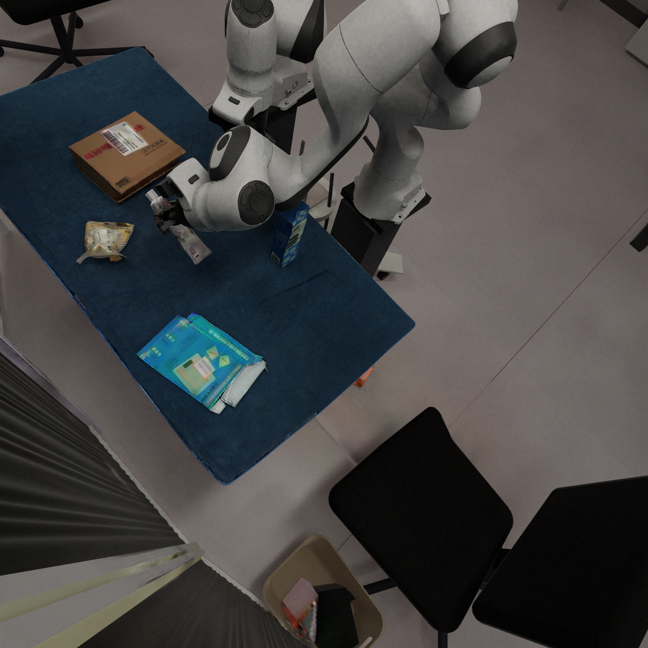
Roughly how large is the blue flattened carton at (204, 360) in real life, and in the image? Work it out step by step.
Real size ≈ 23.6 cm
Edges: (163, 329), (246, 391)
Apparent size = √((246 − 163)² + (391 − 329)²) = 104 px
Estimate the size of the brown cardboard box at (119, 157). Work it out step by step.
Real size ≈ 21.8 cm
Edges: (88, 178), (161, 131)
Apparent size = √((161 − 88)² + (178 − 131)²) = 87 px
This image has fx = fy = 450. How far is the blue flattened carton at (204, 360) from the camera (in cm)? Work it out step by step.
Distance = focal length × real size / apparent size = 450 × 23.6 / 104 = 102.1 cm
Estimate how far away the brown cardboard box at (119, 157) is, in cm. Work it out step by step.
Distance = focal length × real size / apparent size = 450 × 21.8 / 87 = 112.8 cm
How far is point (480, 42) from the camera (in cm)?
59.7
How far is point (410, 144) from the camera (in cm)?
103.1
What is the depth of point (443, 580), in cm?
112.7
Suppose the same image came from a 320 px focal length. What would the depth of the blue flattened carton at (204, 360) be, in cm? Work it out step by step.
Distance = focal length × real size / apparent size = 320 × 23.6 / 104 = 72.6 cm
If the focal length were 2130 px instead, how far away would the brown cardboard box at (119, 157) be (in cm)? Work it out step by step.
Distance = focal length × real size / apparent size = 2130 × 21.8 / 87 = 533.7 cm
